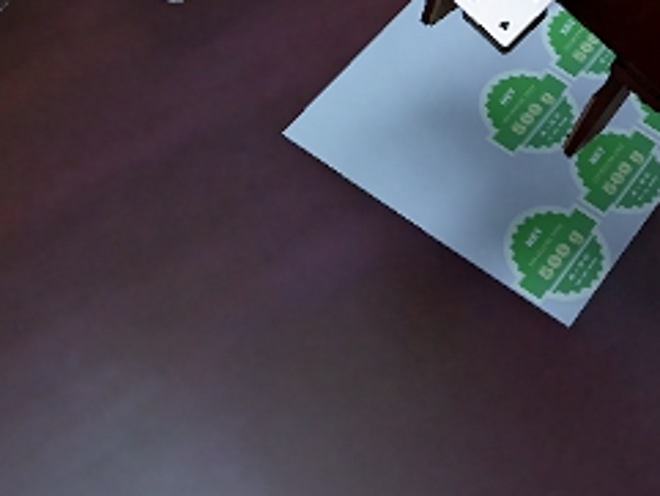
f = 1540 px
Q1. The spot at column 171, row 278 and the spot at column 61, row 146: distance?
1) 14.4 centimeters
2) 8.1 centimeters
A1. 2

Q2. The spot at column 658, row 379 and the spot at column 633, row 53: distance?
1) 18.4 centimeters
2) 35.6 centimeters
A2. 1

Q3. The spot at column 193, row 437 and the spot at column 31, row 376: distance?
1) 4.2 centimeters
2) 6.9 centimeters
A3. 2

